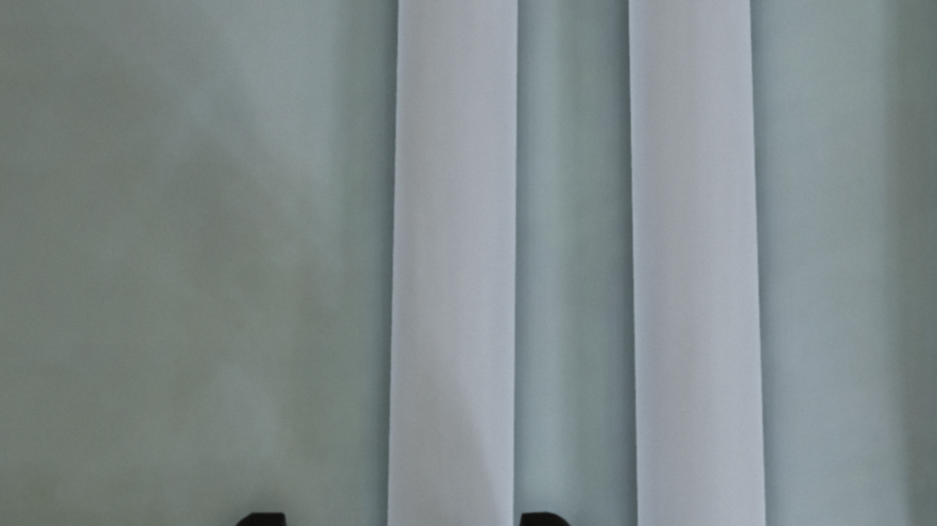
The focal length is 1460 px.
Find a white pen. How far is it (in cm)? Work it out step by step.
Location: (442, 394)
Edges: (392, 308), (514, 309)
Size in pixels = √((514 − 392)² + (309 − 308)²) = 122 px
Actual size ≈ 1.0 cm
Depth = focal length × actual size / size in pixels = 1460 × 1.0 / 122 = 12.0 cm
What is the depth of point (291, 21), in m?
0.135
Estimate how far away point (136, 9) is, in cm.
13.5
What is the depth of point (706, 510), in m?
0.118
